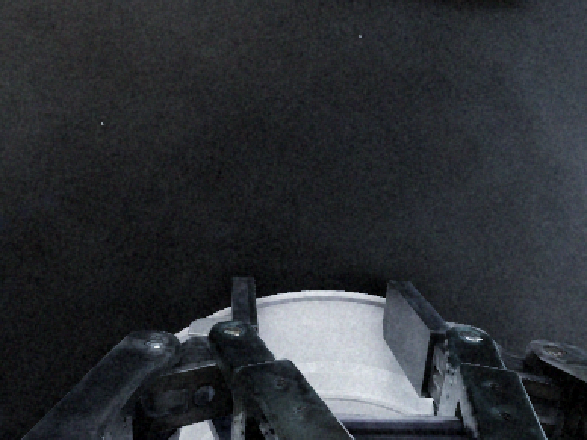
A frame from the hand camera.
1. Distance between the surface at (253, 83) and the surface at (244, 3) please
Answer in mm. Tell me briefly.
Around 29 mm.
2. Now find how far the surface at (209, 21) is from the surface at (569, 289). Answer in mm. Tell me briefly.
Roughly 165 mm in a straight line.
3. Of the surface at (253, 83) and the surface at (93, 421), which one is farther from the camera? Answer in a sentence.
The surface at (253, 83) sits farther back.
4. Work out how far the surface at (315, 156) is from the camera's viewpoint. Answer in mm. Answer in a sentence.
The depth is 175 mm.
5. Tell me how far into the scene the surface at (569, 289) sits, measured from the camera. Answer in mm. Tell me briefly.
About 188 mm from the camera.
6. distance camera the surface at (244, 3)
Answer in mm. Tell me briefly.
About 173 mm from the camera.
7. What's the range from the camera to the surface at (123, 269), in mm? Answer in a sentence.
The camera is 165 mm from the surface at (123, 269).
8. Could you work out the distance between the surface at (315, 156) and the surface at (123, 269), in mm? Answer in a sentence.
It comes to 80 mm.
